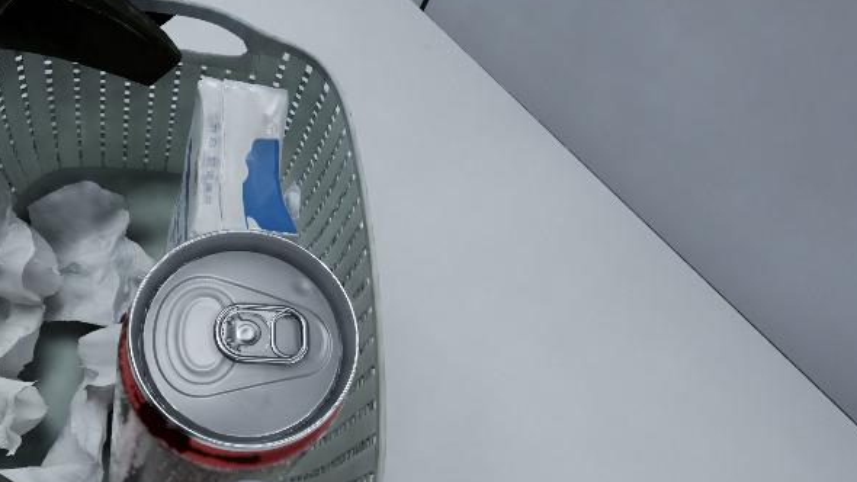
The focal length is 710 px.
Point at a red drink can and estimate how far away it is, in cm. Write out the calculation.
Location: (273, 360)
Endpoints: (127, 307), (297, 462)
Size in pixels = sqrt((297 - 127)^2 + (462 - 307)^2) = 230 px
True size ≈ 5.2 cm
Depth = focal length * true size / size in pixels = 710 * 5.2 / 230 = 16.1 cm
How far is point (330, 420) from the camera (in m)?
0.165
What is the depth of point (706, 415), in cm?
37.2
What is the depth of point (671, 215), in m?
0.424
